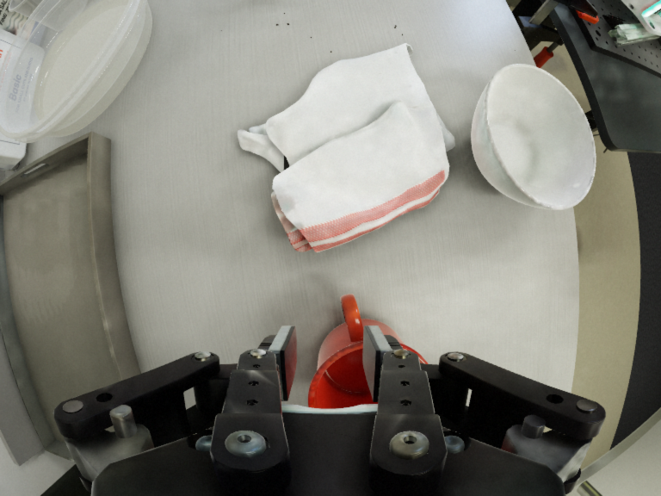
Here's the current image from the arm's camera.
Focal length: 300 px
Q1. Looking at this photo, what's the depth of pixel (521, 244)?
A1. Somewhere near 10.5 inches.

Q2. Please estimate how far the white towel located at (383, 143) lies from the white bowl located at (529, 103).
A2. roughly 6.6 inches

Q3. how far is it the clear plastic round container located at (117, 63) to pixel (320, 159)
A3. It's about 9.7 inches.

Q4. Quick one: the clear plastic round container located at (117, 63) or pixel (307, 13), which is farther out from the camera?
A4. Pixel (307, 13) lies farther out.

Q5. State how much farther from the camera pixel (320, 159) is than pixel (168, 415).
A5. I'd say 6.5 inches.

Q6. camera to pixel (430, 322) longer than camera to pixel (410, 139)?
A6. Yes.

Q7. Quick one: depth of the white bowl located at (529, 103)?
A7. 8.9 inches from the camera.

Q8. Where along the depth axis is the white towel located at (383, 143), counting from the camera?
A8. About 9.1 inches from the camera.

